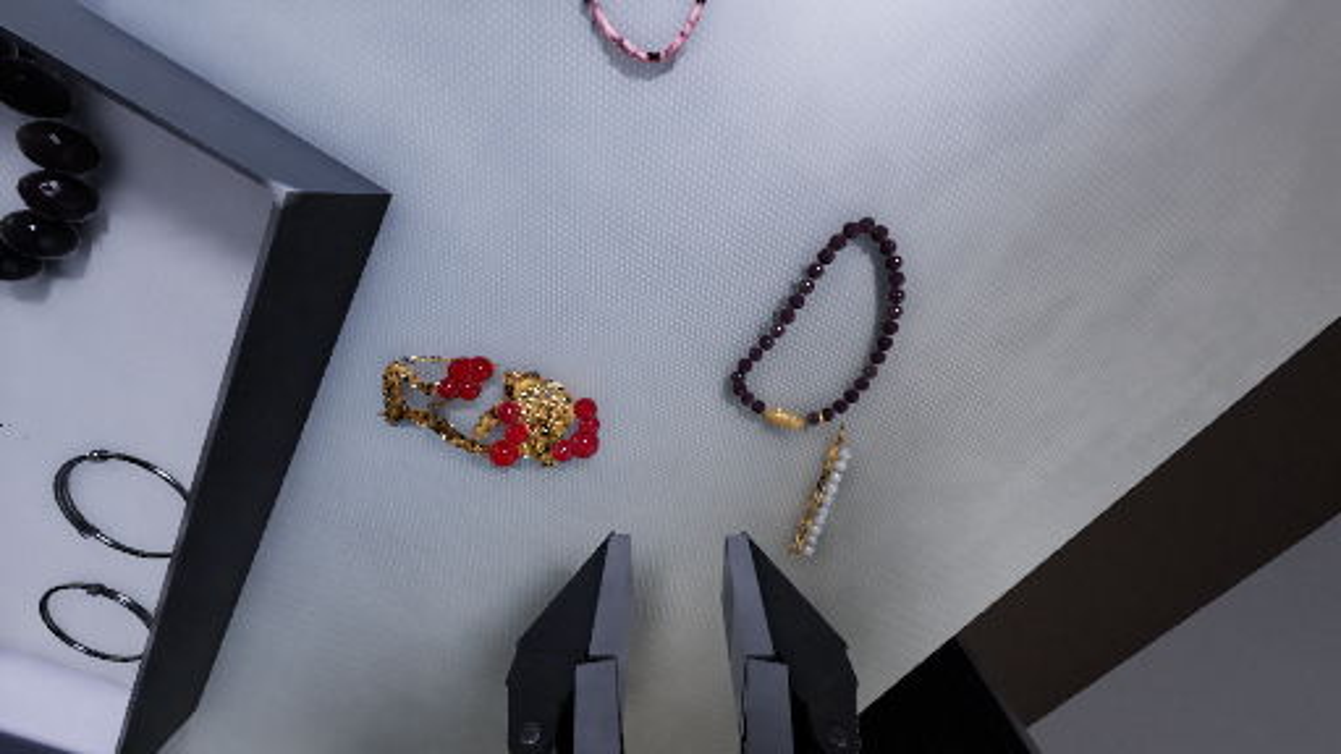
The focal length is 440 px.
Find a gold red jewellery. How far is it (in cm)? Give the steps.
Position in the image: (548, 443)
Endpoints: (382, 382), (599, 439)
Span in the image = √((599 - 382)² + (439 - 382)²) = 224 px
Actual span ≈ 8.2 cm
Distance = focal length × actual span / span in the image = 440 × 8.2 / 224 = 16.1 cm
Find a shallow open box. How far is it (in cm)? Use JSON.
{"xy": [200, 255], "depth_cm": 14.8}
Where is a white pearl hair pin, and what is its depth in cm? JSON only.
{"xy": [836, 456], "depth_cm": 17.6}
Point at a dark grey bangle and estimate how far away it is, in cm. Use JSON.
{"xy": [66, 469], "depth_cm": 17.7}
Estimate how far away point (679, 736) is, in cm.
24.8
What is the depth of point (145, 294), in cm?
15.3
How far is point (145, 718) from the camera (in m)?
0.187
